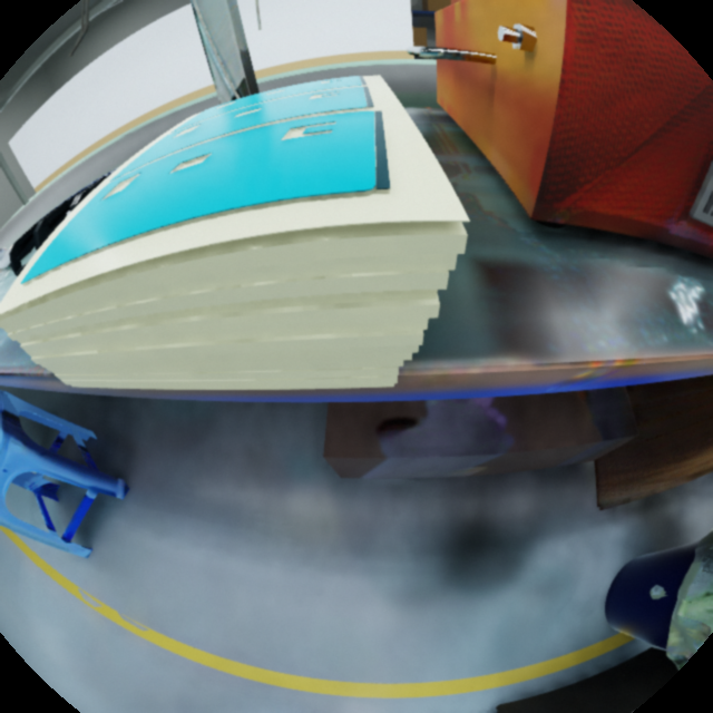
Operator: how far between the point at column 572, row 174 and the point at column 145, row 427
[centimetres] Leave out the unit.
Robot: 119.5
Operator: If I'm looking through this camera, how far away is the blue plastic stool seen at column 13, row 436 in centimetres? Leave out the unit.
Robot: 42.1
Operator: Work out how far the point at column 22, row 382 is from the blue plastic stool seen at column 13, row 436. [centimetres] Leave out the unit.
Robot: 72.8
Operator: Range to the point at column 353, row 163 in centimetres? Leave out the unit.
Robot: 5.5
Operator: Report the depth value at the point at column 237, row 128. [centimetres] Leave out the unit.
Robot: 9.4
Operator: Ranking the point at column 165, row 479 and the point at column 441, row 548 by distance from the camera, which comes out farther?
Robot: point at column 165, row 479
